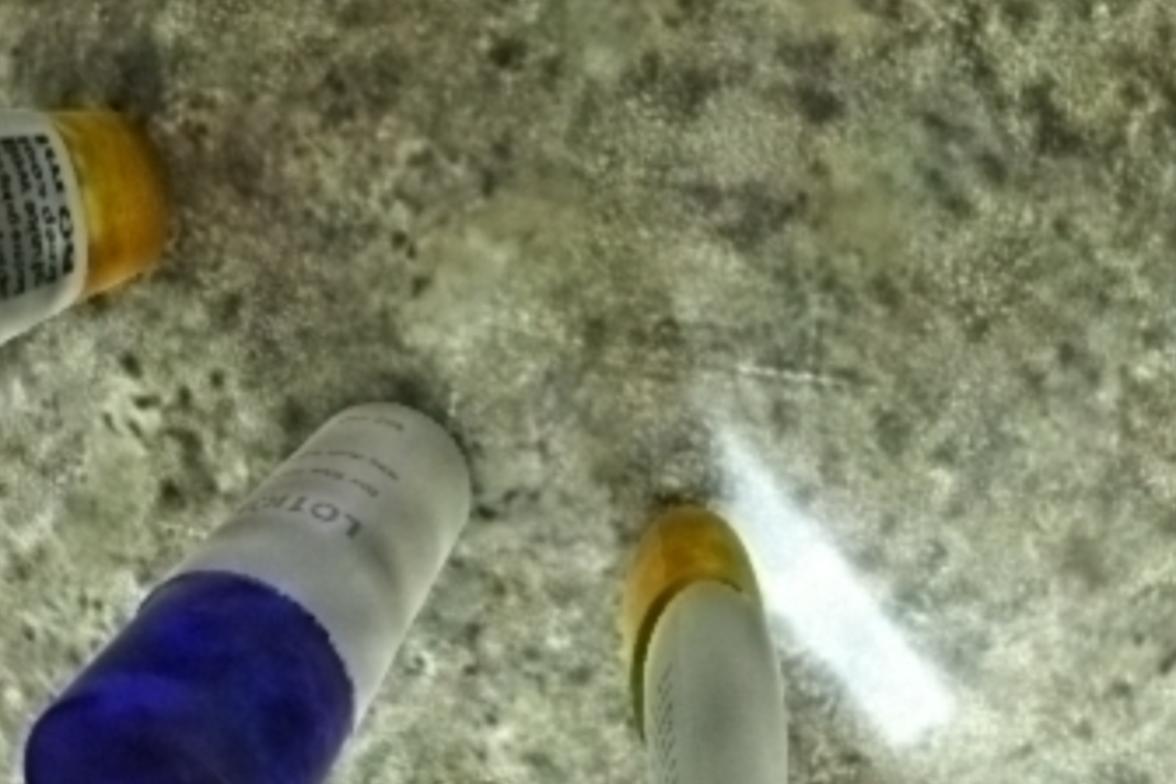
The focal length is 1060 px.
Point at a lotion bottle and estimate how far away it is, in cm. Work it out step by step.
Position in the image: (351, 498)
Edges: (252, 490), (416, 612)
Span in pixels = sqrt((416 - 252)^2 + (612 - 490)^2) = 204 px
Actual span: about 3.5 cm
Distance = focal length * actual span / span in pixels = 1060 * 3.5 / 204 = 18.2 cm
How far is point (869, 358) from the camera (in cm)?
21.4
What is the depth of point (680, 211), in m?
0.20
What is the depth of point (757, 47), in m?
0.19
